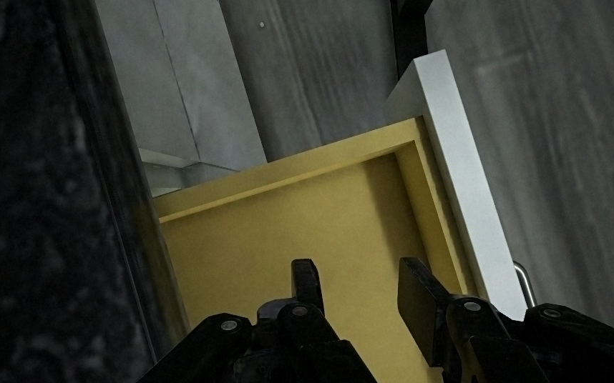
<question>camera to the point at (547, 80) distance pls
[centimeters] Answer in JSON.</question>
<answer>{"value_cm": 106.5}</answer>
<question>Who is nearer to the camera, the point at (434, 161) or the point at (535, 1)? Answer in JSON.</question>
<answer>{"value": "point at (434, 161)"}</answer>
<question>how far apart the point at (547, 80) and the point at (587, 378)
[centimeters] Answer in JSON.</question>
<answer>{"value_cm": 109.9}</answer>
<question>Please identify which of the point at (497, 118) and the point at (514, 322) is nearest the camera. Answer in JSON.</question>
<answer>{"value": "point at (514, 322)"}</answer>
<question>Can you see whether the point at (587, 378) or the point at (18, 56) is farther from the camera? Answer in JSON.</question>
<answer>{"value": "point at (18, 56)"}</answer>
<question>Roughly how far is the point at (434, 161) from the point at (514, 322) in the actual scene? [centimeters] Answer in JSON.</question>
<answer>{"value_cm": 16.5}</answer>
<question>what is distance between the point at (18, 56) and the point at (497, 118)
[centimeters] Answer in JSON.</question>
<answer>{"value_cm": 103.3}</answer>
